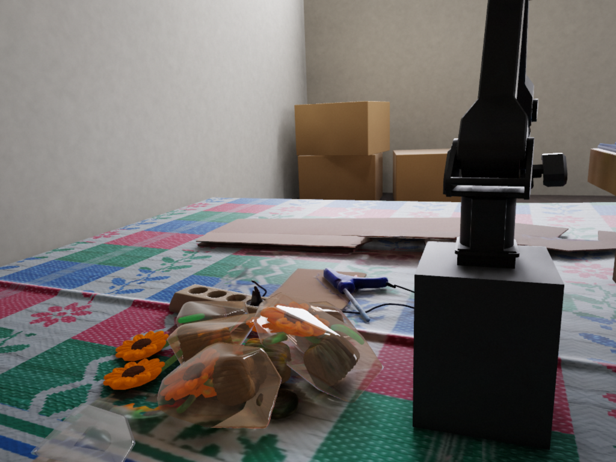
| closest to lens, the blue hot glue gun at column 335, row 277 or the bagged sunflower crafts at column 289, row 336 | the bagged sunflower crafts |
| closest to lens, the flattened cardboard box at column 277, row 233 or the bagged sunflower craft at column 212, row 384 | the bagged sunflower craft |
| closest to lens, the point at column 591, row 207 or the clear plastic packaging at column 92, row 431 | the clear plastic packaging at column 92, row 431 |
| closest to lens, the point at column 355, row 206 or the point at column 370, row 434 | the point at column 370, row 434 |
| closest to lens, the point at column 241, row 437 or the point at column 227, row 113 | the point at column 241, row 437 |
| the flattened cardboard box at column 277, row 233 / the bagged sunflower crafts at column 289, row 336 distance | 80.4 cm |
